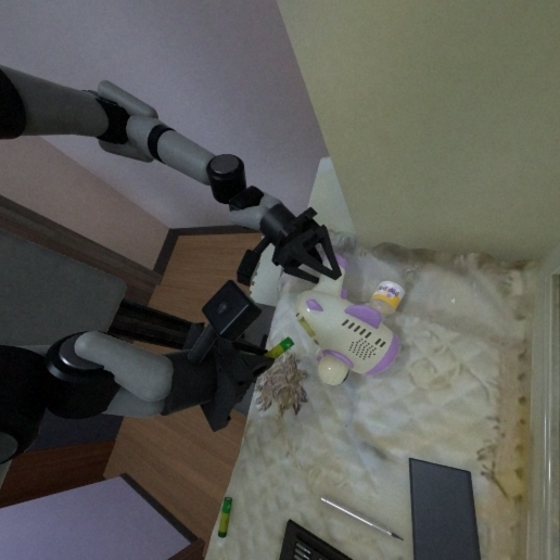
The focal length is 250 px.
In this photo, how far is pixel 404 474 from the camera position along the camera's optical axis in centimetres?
30.8

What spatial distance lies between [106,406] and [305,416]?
0.955 ft

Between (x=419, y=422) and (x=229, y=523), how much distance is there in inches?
13.34

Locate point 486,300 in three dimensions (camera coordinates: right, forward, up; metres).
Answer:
(0.278, 0.349, -0.031)

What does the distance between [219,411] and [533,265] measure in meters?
0.410

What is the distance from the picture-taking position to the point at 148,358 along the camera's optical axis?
7.83 inches

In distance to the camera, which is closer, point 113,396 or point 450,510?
point 113,396

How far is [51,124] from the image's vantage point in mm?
371

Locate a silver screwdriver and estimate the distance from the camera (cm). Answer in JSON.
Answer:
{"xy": [334, 504], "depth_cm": 31.6}

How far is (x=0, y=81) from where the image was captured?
0.297 m

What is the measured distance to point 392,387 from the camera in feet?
1.161

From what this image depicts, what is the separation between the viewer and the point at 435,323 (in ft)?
1.202

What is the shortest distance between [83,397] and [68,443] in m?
1.614

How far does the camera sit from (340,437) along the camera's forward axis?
0.353 metres

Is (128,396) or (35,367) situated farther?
(128,396)

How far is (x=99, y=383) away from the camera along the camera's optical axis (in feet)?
0.579

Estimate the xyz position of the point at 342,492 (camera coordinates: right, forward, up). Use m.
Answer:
(0.086, 0.325, -0.298)
